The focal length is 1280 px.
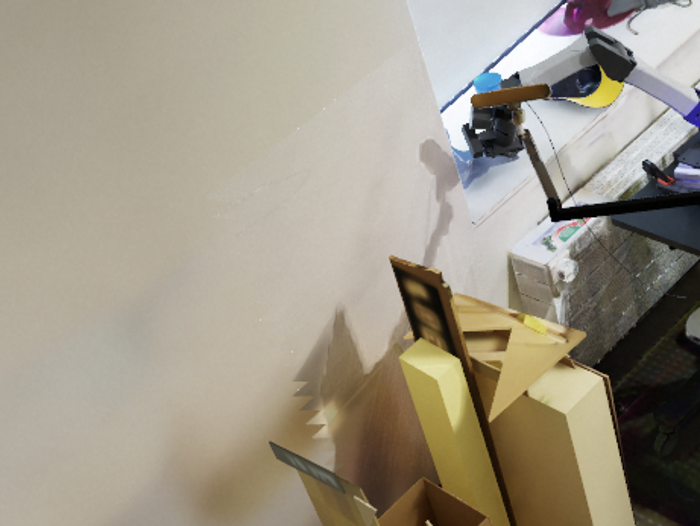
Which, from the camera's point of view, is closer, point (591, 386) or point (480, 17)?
point (591, 386)

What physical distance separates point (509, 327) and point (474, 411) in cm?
22.1

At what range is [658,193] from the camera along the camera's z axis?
3.220 m

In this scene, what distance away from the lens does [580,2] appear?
3816 mm

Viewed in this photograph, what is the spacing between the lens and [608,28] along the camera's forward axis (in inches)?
150.01

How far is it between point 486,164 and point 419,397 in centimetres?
66.9

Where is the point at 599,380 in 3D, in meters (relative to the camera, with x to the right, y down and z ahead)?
(0.549, 0.259, 2.837)

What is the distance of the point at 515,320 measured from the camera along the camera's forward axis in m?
2.987

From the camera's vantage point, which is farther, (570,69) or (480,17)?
(480,17)

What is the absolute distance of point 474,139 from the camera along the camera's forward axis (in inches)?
125.07

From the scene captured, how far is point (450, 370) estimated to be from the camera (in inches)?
115.05

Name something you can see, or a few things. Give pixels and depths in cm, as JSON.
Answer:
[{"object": "tall carton", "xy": [448, 415], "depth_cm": 297.1}]

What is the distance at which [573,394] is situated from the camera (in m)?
2.825

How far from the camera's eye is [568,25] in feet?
12.609

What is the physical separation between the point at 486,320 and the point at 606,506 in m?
0.520

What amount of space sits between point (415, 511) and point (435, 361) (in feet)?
1.172

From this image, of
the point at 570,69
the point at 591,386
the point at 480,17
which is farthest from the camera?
the point at 480,17

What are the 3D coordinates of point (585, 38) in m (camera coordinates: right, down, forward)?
(0.556, -0.529, 3.028)
